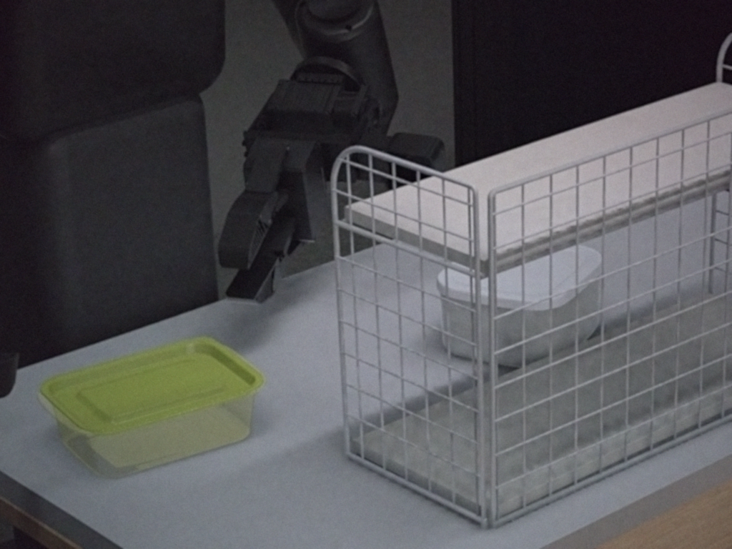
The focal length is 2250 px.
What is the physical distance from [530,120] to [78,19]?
1641mm

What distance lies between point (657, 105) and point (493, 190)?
1.124 ft

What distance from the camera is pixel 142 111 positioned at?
73.95 inches

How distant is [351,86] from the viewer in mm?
1985

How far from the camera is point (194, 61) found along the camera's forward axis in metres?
1.883

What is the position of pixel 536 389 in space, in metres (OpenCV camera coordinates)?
(0.131, 0.088, 1.724)

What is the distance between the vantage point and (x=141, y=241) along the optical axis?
1.908m

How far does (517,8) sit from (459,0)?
0.182 meters

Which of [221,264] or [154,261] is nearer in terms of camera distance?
[221,264]

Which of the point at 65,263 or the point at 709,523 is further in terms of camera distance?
the point at 65,263

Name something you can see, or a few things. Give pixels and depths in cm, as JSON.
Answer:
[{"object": "translucent food container", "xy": [125, 454], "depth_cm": 164.2}]

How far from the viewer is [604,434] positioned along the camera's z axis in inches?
64.91

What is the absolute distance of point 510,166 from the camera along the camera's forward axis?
1648 mm

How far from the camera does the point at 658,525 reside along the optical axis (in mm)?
1597

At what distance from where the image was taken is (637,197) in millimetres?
1549

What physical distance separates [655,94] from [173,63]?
138.0 centimetres

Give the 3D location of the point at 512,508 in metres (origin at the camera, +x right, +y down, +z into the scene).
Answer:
(0.103, 0.163, 1.571)
